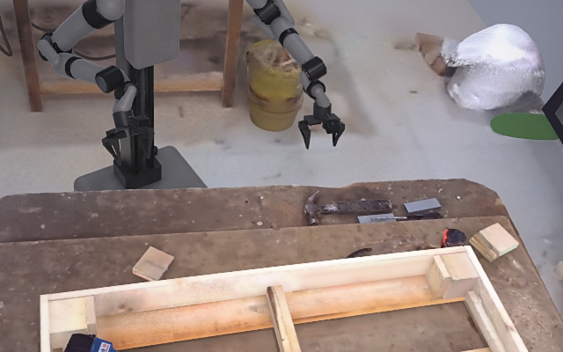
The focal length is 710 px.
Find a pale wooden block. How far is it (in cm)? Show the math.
Pixel: (155, 266)
Opposite edges: (143, 277), (163, 251)
Apparent span = √((163 - 143)² + (277 - 251)²) = 33 px
Actual span ≈ 8.7 cm
Distance = focal length × actual span / apparent span = 710 × 8.7 / 33 = 187.2 cm
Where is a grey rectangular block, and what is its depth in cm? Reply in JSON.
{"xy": [428, 202], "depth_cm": 207.7}
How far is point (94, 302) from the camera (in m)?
1.57
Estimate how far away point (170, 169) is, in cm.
296.6
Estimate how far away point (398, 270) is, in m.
1.77
